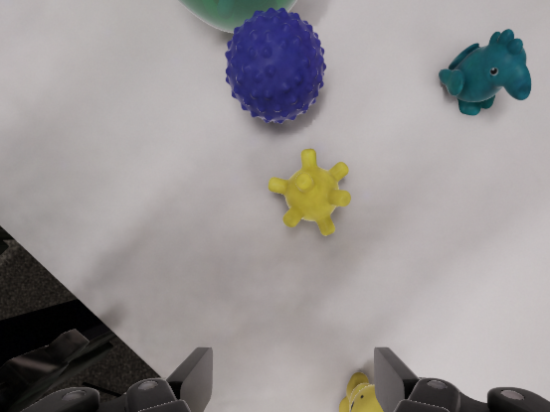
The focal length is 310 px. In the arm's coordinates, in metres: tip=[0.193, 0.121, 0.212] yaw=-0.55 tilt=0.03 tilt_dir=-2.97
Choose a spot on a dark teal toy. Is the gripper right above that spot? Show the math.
Dark teal toy: pixel (504, 58)
Going straight down, the gripper lands at: (295, 297)
Error right in the image ≈ 0.165 m
Error up in the image ≈ 0.200 m
Image right, in the arm's axes = (cos(yaw), sin(yaw)) = (cos(-0.55), sin(-0.55)) = (0.853, -0.523)
Image up, in the arm's axes = (-sin(yaw), cos(yaw)) = (0.523, 0.853)
Move = error right × image right + error up × image up = 0.165 × (0.853, -0.523) + 0.200 × (0.523, 0.853) = (0.245, 0.084) m
Target = tip + move = (0.193, 0.121) + (0.245, 0.084) = (0.438, 0.205) m
Length of the move = √(0.245² + 0.084²) = 0.259 m
Lined up (within 0.02 m)? 0.259 ≥ 0.02, so no
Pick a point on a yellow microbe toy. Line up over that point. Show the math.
Yellow microbe toy: pixel (303, 188)
Going straight down, the gripper lands at: (295, 297)
Error right in the image ≈ 0.008 m
Error up in the image ≈ 0.096 m
Image right, in the arm's axes = (cos(yaw), sin(yaw)) = (cos(-0.55), sin(-0.55)) = (0.853, -0.523)
Image up, in the arm's axes = (-sin(yaw), cos(yaw)) = (0.523, 0.853)
Move = error right × image right + error up × image up = 0.008 × (0.853, -0.523) + 0.096 × (0.523, 0.853) = (0.057, 0.078) m
Target = tip + move = (0.193, 0.121) + (0.057, 0.078) = (0.250, 0.199) m
Length of the move = √(0.057² + 0.078²) = 0.097 m
Already lined up (within 0.02 m)? 0.097 ≥ 0.02, so no
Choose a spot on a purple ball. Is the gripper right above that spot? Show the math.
Purple ball: pixel (266, 74)
Going straight down, the gripper lands at: (295, 297)
Error right in the image ≈ -0.021 m
Error up in the image ≈ 0.180 m
Image right, in the arm's axes = (cos(yaw), sin(yaw)) = (cos(-0.55), sin(-0.55)) = (0.853, -0.523)
Image up, in the arm's axes = (-sin(yaw), cos(yaw)) = (0.523, 0.853)
Move = error right × image right + error up × image up = -0.021 × (0.853, -0.523) + 0.180 × (0.523, 0.853) = (0.076, 0.165) m
Target = tip + move = (0.193, 0.121) + (0.076, 0.165) = (0.269, 0.286) m
Length of the move = √(0.076² + 0.165²) = 0.182 m
Lined up (within 0.02 m)? 0.182 ≥ 0.02, so no
